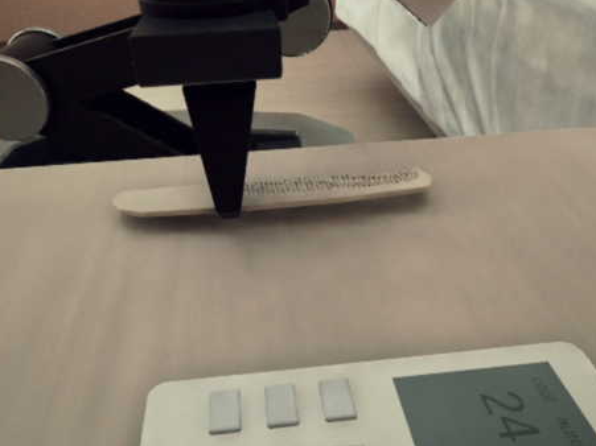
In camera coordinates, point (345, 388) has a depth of 15.4 centimetres.
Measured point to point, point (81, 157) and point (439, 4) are 89.9 centimetres apart.
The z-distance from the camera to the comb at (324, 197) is 26.2 centimetres.
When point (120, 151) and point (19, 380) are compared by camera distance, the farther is point (120, 151).
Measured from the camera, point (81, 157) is 97.9 centimetres away.
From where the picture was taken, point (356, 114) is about 166.7 centimetres away.
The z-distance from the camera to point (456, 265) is 23.3 centimetres.
